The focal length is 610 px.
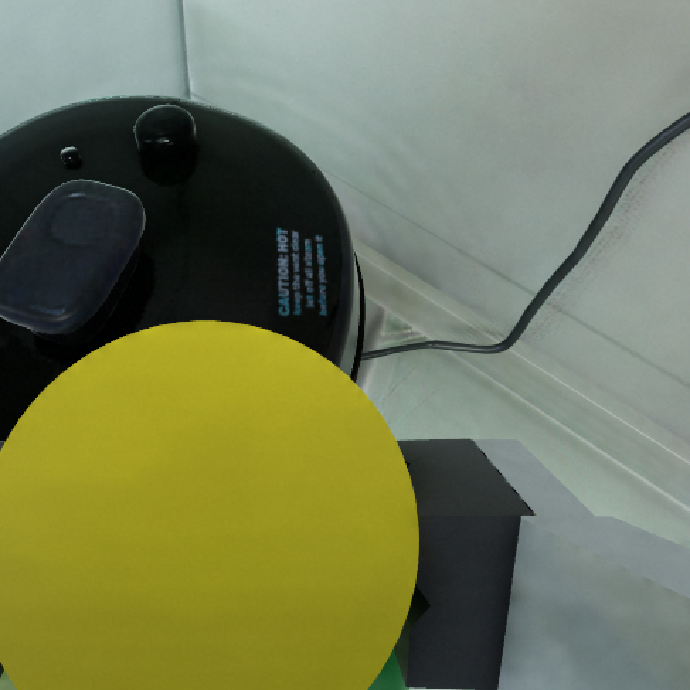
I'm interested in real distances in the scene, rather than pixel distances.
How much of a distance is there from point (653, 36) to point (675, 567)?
0.35 m

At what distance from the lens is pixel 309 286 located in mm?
307

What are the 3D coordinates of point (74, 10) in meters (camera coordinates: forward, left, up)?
(0.394, 0.194, 0.238)

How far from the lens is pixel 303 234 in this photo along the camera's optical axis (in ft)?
1.05

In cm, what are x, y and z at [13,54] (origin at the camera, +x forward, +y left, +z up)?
(37.1, 22.6, 19.8)

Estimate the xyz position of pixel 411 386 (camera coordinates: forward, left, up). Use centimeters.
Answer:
(56.4, -5.1, -3.4)

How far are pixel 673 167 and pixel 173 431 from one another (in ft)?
1.27

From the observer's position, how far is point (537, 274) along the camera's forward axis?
48.5 centimetres

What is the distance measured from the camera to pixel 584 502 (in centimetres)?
54.0

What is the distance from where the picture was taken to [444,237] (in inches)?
20.13

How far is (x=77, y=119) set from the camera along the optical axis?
1.114 feet

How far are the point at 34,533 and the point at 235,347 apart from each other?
0.02 metres

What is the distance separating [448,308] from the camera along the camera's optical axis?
1.823 feet

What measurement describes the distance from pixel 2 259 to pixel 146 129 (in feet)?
0.37

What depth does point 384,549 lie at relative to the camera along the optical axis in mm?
52

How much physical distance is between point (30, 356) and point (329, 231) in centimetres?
16.5

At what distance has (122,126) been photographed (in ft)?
1.11
